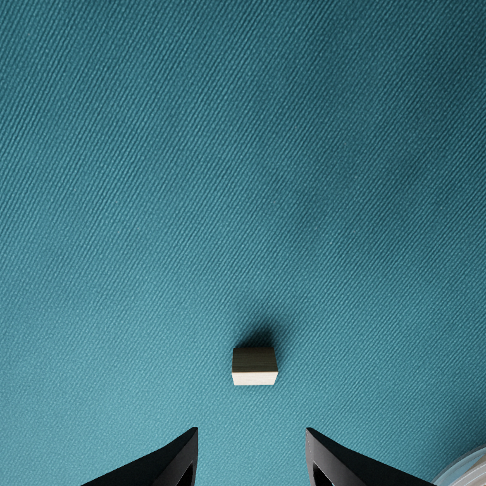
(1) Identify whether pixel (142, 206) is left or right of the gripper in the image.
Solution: Left.
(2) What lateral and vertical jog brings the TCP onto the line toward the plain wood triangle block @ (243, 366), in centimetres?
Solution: 0.3 centimetres to the left; 1.6 centimetres up.
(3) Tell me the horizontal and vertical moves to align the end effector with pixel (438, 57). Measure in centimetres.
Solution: 10.6 centimetres to the right; 19.5 centimetres up.
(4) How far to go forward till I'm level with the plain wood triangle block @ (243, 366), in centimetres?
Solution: About 4.4 centimetres.
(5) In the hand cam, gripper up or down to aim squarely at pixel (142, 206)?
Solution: Up.
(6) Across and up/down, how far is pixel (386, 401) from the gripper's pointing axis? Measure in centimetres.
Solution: 9.6 centimetres to the right; 2.1 centimetres down.
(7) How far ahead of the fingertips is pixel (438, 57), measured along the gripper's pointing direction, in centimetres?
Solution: About 3.4 centimetres.
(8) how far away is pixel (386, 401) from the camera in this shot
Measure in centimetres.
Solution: About 21.2 centimetres.
